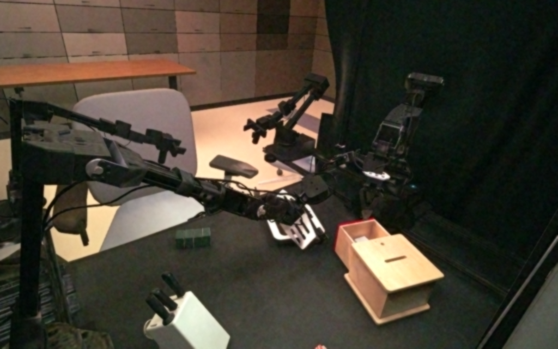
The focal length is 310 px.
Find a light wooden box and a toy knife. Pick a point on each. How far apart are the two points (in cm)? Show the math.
Light wooden box: pixel (384, 286), depth ≈ 64.4 cm
Toy knife: pixel (176, 286), depth ≈ 55.7 cm
Gap in the image plane ≈ 40.1 cm
Depth gap = 64.4 - 55.7 = 8.7 cm
Straight-line distance = sqrt(gap in the image plane^2 + depth gap^2) = sqrt(40.1^2 + 8.7^2) = 41.0 cm
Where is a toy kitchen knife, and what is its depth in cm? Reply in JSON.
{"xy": [172, 305], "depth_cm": 53.4}
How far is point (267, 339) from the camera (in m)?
0.642
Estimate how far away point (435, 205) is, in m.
1.085
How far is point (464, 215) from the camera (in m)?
0.992
